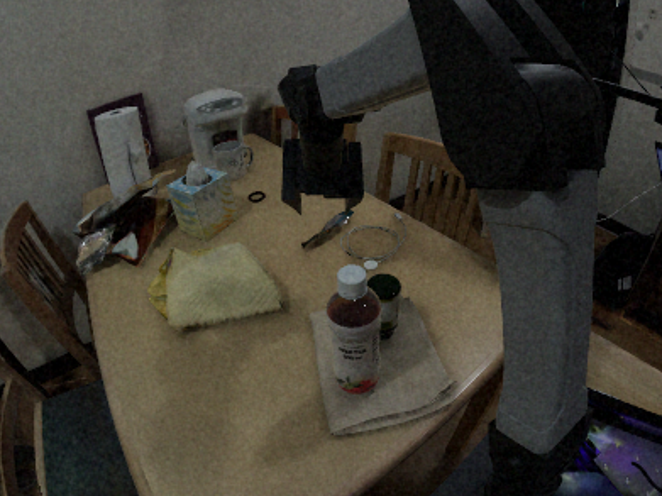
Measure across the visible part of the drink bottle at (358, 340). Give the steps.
Physical size ≈ 5.5 cm
Endpoints: (331, 340), (378, 340)
Apparent size = 378 - 331 = 47 px
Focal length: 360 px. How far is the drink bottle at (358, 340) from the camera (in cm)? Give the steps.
Depth = focal length * physical size / apparent size = 360 * 5.5 / 47 = 42.1 cm
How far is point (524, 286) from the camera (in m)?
0.196
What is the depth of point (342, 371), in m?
0.434
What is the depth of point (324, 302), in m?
0.639
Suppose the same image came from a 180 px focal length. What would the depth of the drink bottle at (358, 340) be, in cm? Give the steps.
Depth = focal length * physical size / apparent size = 180 * 5.5 / 47 = 21.1 cm
